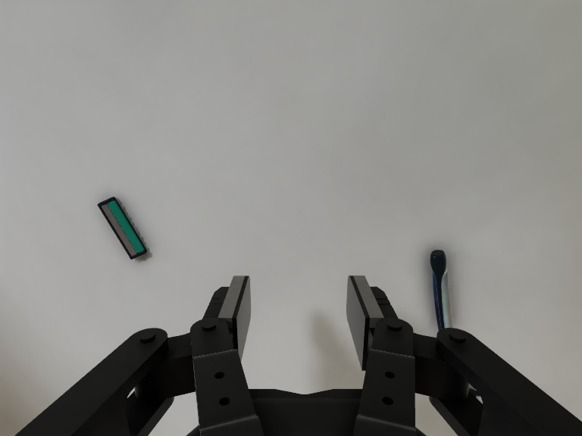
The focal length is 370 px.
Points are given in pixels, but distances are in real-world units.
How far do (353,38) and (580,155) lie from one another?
0.15 m

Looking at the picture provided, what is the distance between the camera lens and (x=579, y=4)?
0.20 metres

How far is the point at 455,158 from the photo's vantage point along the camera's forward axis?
0.717 ft

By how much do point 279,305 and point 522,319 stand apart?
16.5 centimetres

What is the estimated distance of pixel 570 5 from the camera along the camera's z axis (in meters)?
0.20

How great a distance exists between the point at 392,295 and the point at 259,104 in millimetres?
146

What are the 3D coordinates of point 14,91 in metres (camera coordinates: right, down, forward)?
(-0.150, -0.069, 0.203)

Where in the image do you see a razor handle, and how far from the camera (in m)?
(444, 292), 0.232 m

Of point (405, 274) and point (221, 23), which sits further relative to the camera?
point (405, 274)

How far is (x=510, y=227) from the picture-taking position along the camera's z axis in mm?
232

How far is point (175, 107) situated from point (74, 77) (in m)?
0.06

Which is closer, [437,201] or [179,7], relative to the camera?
[179,7]

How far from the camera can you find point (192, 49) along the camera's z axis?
0.650 feet

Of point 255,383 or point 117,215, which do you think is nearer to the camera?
point 117,215

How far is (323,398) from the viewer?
9.5 centimetres

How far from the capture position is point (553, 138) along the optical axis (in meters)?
0.22

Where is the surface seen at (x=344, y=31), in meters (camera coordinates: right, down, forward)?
(0.028, -0.099, 0.197)

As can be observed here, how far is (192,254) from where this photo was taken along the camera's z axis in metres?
0.23

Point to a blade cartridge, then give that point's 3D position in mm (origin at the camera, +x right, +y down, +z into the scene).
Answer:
(125, 227), at (-98, 6, 221)
